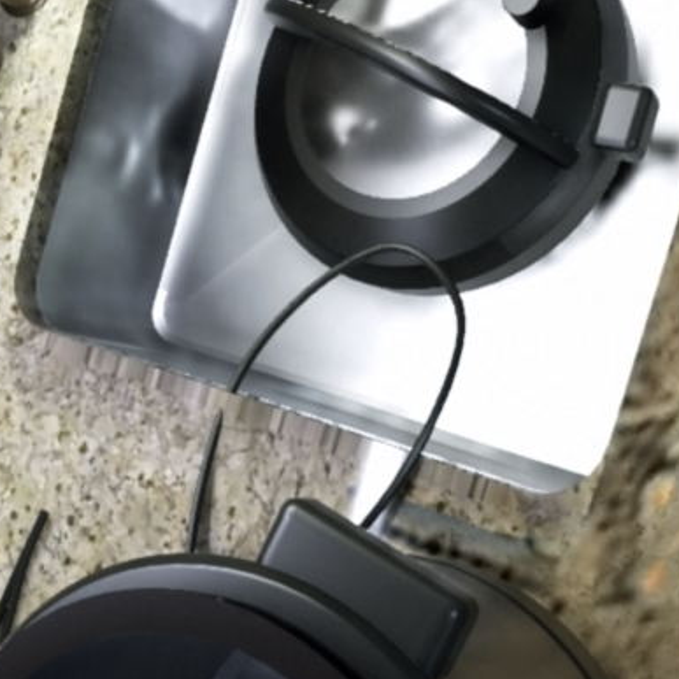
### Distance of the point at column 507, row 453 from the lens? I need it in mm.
Roughly 713 mm

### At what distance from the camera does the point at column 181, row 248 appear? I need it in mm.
Roughly 862 mm

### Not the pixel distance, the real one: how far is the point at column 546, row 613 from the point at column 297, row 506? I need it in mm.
Roughly 190 mm

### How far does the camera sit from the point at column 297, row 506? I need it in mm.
Roughly 398 mm

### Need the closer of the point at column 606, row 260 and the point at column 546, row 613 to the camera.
The point at column 546, row 613

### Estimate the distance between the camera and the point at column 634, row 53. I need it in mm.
Roughly 707 mm

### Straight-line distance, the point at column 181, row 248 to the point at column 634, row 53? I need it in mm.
Roughly 355 mm

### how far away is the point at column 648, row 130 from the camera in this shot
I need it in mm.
Roughly 676 mm

